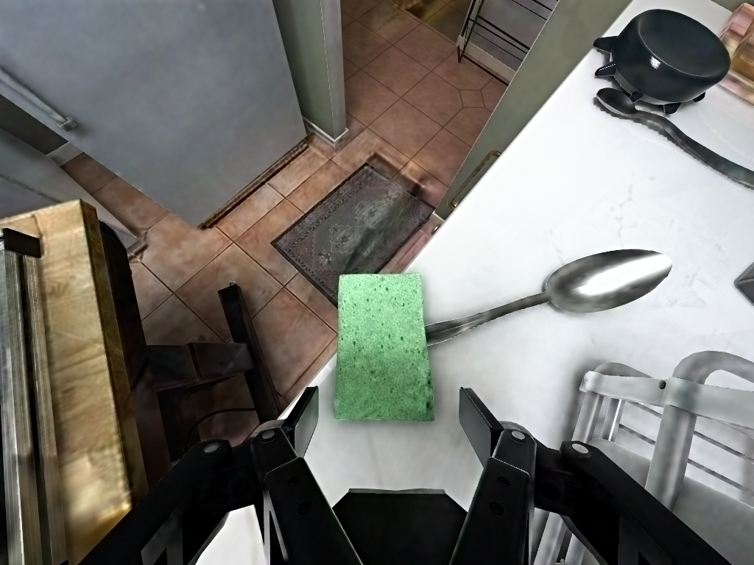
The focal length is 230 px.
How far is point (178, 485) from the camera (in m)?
0.069
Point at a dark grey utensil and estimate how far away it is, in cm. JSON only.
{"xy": [628, 109], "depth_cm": 28.1}
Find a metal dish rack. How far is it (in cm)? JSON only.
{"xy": [681, 394], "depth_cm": 11.3}
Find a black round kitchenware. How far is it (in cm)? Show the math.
Pixel: (669, 70)
Edge pixels: (621, 31), (707, 90)
Apparent span = √((707 - 621)² + (90 - 31)²) = 104 px
Real span ≈ 12.0 cm
Depth = focal length · real span / apparent span = 230 · 12.0 / 104 = 26.5 cm
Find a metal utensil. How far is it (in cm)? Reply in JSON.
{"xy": [581, 292], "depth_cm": 20.7}
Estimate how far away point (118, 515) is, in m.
0.304
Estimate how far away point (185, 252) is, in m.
1.115
